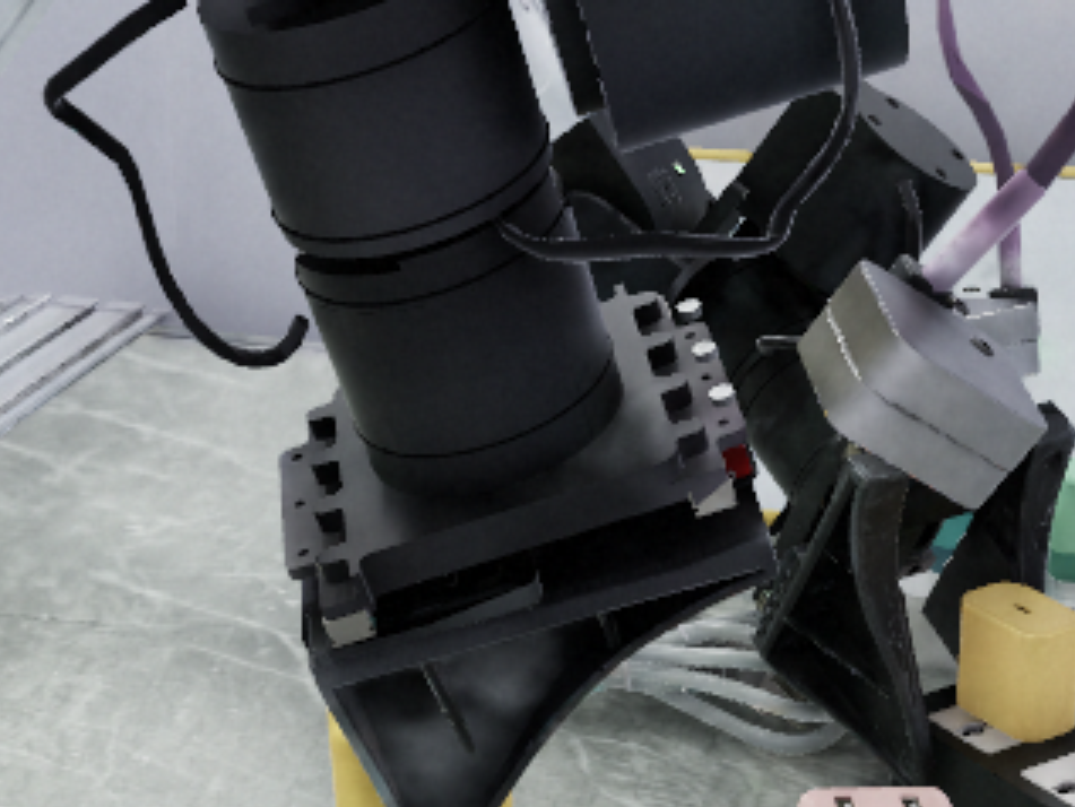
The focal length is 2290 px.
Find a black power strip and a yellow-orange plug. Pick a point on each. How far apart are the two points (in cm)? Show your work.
Black power strip: pixel (1059, 805), depth ~ 76.2 cm
Yellow-orange plug: pixel (1005, 625), depth ~ 79.1 cm
Offset across the image ~ 6.1 cm
Depth offset = 79.1 - 76.2 = 2.9 cm
Total distance = sqrt(offset across the image**2 + depth offset**2) = sqrt(6.1**2 + 2.9**2) = 6.8 cm
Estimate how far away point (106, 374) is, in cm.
122.9
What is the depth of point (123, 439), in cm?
114.2
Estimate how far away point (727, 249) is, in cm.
42.6
